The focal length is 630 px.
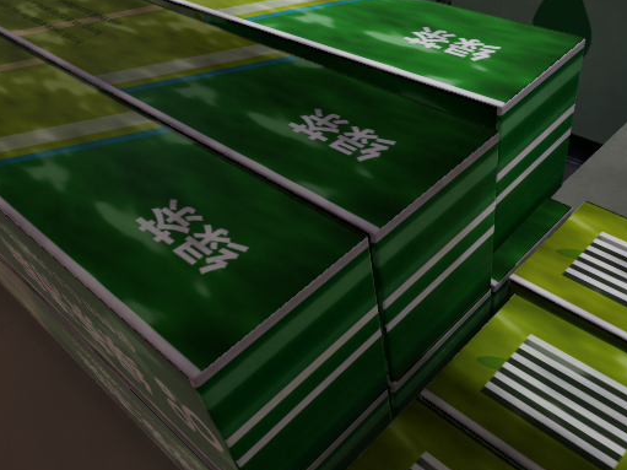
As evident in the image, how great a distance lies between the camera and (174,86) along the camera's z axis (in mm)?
158

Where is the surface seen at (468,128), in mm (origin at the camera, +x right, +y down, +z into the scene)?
(31, -22, 126)

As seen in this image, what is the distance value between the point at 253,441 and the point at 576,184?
3.197 feet

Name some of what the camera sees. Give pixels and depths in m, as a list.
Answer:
- toothpaste box [366, 135]: 0.130 m

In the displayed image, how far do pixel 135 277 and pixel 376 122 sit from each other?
5.9 cm

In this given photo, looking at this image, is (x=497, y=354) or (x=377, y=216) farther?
(x=497, y=354)

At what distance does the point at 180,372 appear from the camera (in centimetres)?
9.4

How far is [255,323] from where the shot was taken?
97mm

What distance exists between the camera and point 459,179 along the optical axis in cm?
12.1

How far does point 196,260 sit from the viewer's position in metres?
0.110

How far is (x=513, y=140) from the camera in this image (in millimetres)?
143

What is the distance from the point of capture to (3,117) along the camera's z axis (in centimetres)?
16.0

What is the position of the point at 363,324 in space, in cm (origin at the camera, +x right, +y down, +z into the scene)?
(1.0, 1.7, 11.9)

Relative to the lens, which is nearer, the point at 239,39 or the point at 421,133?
the point at 421,133

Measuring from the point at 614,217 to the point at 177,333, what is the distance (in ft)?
0.404

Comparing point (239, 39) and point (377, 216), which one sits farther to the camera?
point (239, 39)

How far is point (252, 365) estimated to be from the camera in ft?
0.327
